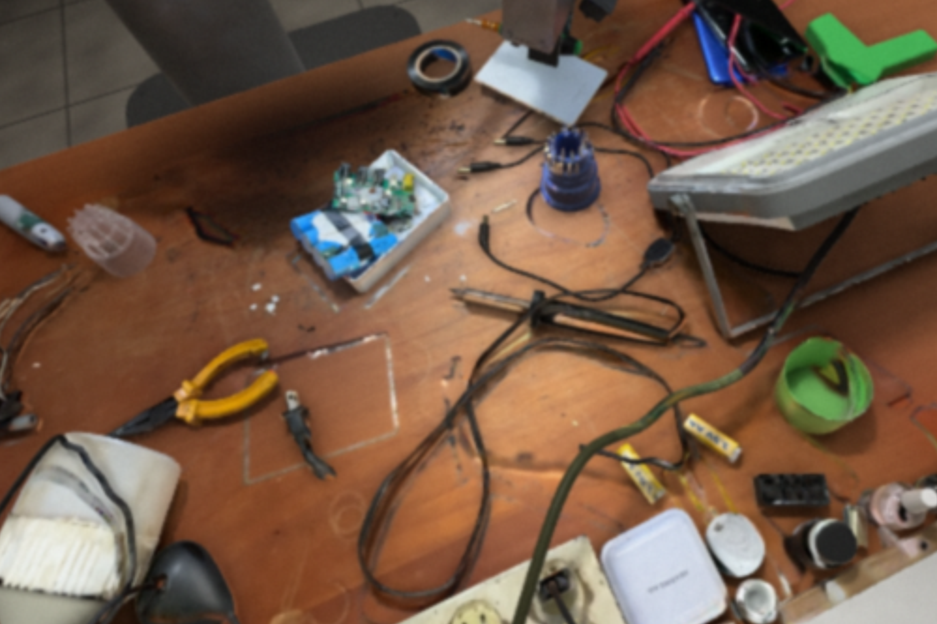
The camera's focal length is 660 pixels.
please estimate depth for the white round lamp at (60, 564) Answer: Around 0.42 metres.
How much is the width of the dark container at (816, 536)? Answer: 0.04 metres, roughly.
ok so the black cable at (476, 386) and the led floodlight at (782, 178), which one is further away from the camera in this shot Answer: The black cable sits farther back.
